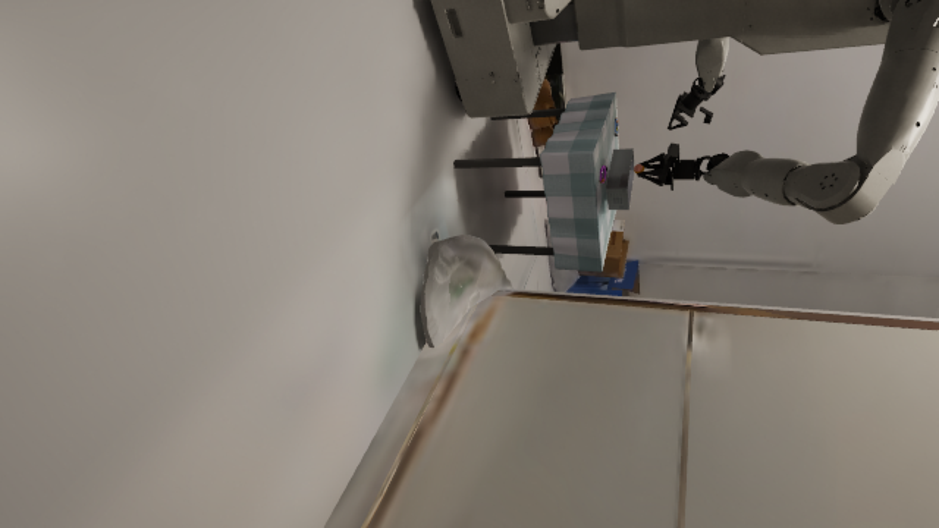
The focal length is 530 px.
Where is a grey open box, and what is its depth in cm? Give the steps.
Pixel: (619, 194)
Edges: (619, 149), (619, 209)
Apparent span = 209 - 149 = 60 px
Physical span ~ 20.6 cm
Depth = focal length * physical span / apparent span = 530 * 20.6 / 60 = 182.0 cm
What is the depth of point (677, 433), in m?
1.14
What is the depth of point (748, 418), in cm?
113.8
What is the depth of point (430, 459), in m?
1.21
